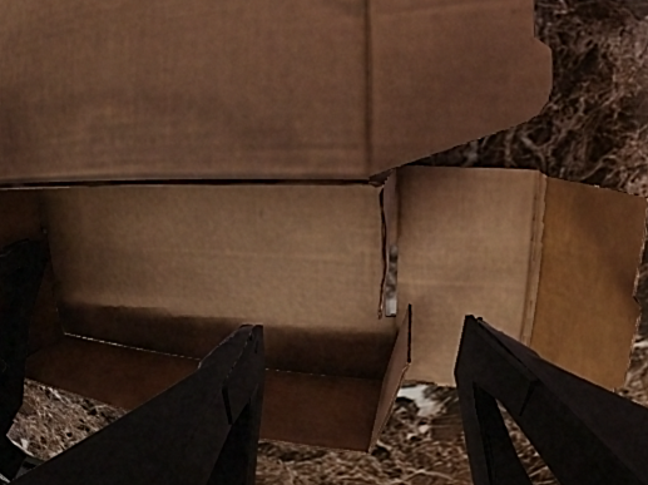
What distance is there between the point at (x=305, y=396) and the point at (x=386, y=132) in millimetres? Digits only.
113
Depth estimate for the point at (x=169, y=241), please. In millimetres, please. Digits only.
193
Depth-wise, the point at (x=494, y=422) or the point at (x=386, y=132): which comes first?
point at (x=494, y=422)
How far back from the lens is the point at (x=305, y=396) in millimetres? Digits only.
177
Depth to the point at (x=490, y=387), please. In millimetres, please. Digits only.
78
The point at (x=582, y=64) is how far from the point at (x=419, y=443) in millimetres? Digits only.
174
